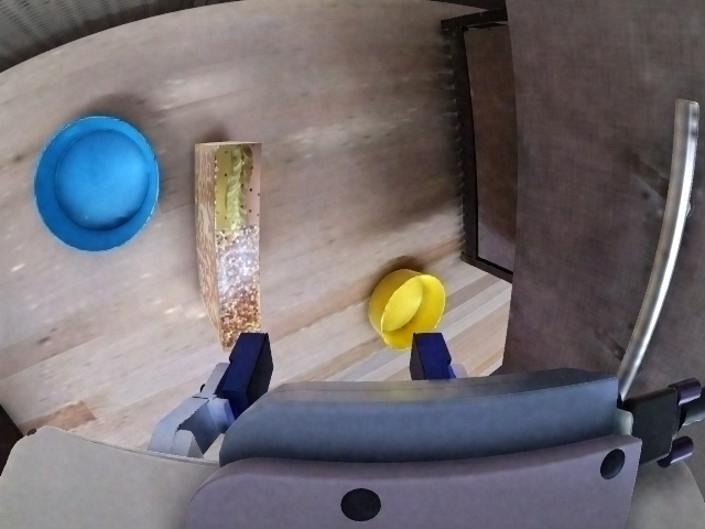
How much distance separates the camera from the surface at 409,395? -> approx. 5.7 centimeters
what depth is the yellow bowl at 391,309 at -> approx. 52.0 centimeters
Find the distance between the blue bowl at 121,184 and the camera. -> approx. 28.3 centimeters
What distance is the granola bar box at 236,231 from the camera at? -> approx. 24.6 centimeters
